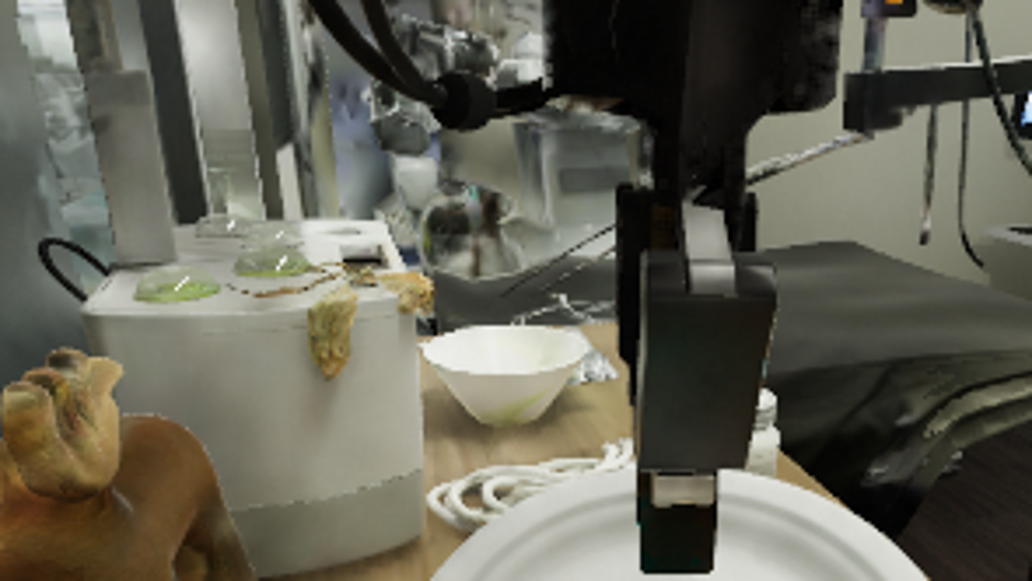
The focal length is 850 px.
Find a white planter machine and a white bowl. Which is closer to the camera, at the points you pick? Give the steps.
White planter machine: pixel (323, 505), depth: about 43.3 cm
White bowl: pixel (481, 379), depth: about 59.7 cm
Compare the depths: 43.3 < 59.7
Closer to the camera: white planter machine
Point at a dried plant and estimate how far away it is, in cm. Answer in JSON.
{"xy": [330, 337], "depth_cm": 39.9}
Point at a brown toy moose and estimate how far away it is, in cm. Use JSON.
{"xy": [96, 554], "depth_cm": 26.6}
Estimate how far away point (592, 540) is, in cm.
38.4
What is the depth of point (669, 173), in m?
0.186
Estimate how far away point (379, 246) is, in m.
0.548
